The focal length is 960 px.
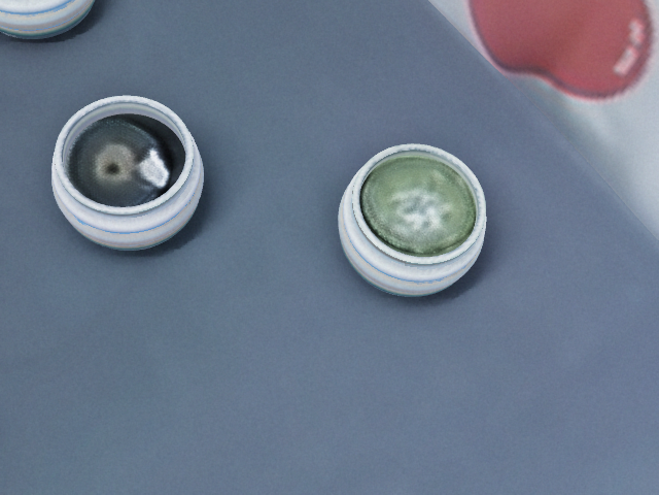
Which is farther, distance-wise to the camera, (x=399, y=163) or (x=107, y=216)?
(x=399, y=163)

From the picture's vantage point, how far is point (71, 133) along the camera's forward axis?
0.405 metres

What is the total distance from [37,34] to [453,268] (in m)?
0.225

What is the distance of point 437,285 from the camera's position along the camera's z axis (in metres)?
0.407

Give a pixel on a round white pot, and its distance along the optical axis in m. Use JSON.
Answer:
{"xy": [122, 164], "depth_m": 0.410}

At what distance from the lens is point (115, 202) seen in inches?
15.81

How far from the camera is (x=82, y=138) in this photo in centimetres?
41.3

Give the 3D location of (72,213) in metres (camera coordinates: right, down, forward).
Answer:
(-0.106, -0.014, 0.398)

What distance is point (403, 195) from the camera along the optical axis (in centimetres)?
41.1

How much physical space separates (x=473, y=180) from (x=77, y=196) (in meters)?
0.165

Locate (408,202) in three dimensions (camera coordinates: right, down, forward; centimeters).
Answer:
(3.4, -1.9, 41.0)

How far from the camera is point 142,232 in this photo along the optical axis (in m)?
0.401

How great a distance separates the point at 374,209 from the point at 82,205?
120mm

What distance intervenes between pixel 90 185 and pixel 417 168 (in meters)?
0.139

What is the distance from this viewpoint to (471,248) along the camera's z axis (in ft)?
1.321

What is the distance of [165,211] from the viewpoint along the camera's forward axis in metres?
0.398
